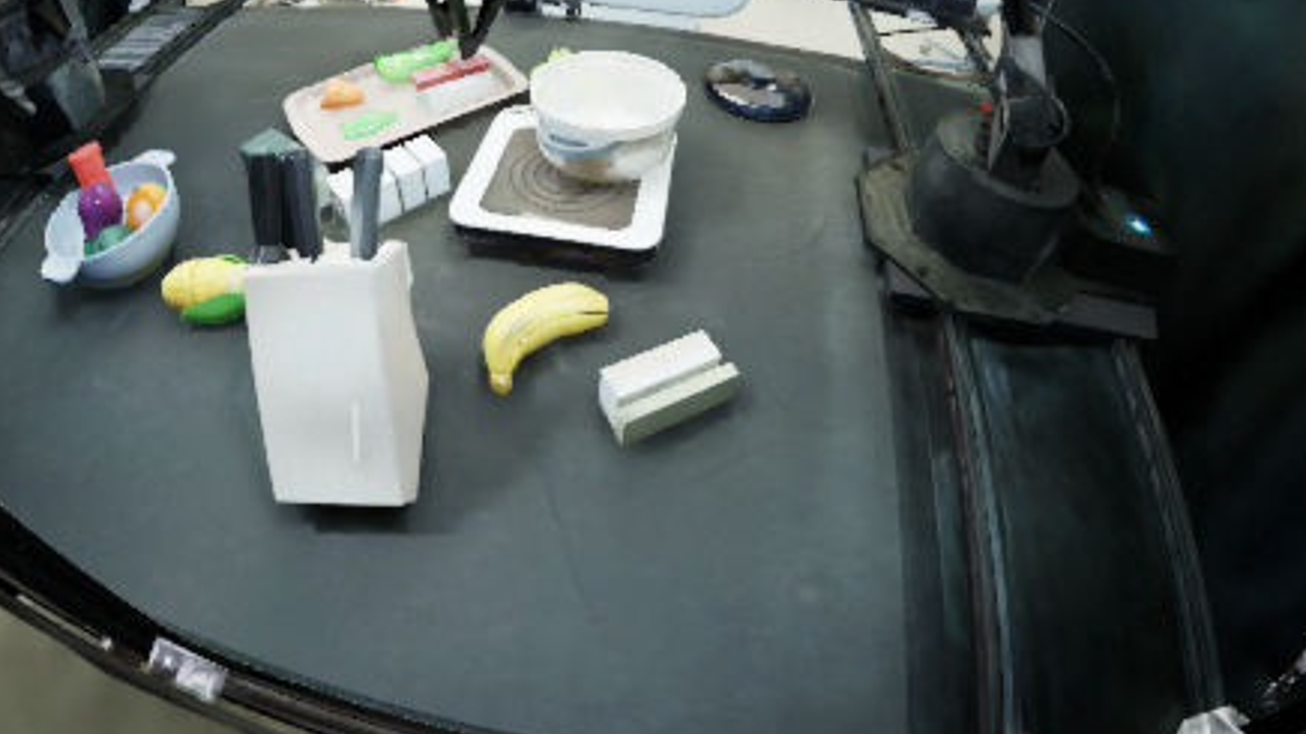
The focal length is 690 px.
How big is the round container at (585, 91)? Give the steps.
Actual size ≈ 10.1 cm
Edges: (536, 116), (679, 116)
Apparent size = 679 − 536 = 143 px
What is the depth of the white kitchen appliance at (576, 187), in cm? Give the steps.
Actual size ≈ 15.4 cm
Edges: (467, 170), (667, 202)
Apparent size = √((667 − 467)² + (202 − 170)²) = 203 px
Depth = focal length × actual size / apparent size = 690 × 15.4 / 203 = 52.3 cm
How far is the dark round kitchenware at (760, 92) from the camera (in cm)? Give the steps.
Actual size ≈ 11.7 cm
Edges: (700, 84), (814, 100)
Apparent size = √((814 − 700)² + (100 − 84)²) = 115 px
Depth = focal length × actual size / apparent size = 690 × 11.7 / 115 = 70.2 cm
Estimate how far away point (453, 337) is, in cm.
44.9
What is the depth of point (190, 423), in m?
0.39
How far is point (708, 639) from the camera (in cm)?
32.1
